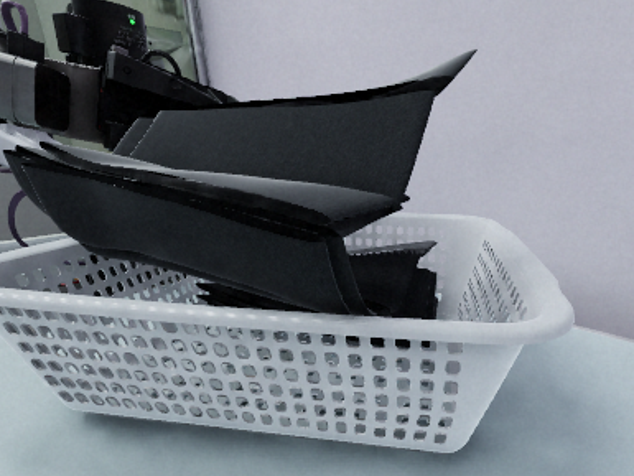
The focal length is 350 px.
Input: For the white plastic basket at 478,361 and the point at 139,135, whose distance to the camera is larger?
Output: point at 139,135
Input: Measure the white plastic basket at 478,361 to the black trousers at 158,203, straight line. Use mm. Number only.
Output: 158
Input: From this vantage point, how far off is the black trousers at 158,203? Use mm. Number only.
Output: 172
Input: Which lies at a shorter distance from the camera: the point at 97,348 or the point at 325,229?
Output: point at 325,229
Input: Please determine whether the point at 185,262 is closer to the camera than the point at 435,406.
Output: nope
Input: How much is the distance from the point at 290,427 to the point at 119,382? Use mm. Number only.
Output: 106
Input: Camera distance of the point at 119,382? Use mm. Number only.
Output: 233
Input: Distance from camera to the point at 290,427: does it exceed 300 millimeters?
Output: nope
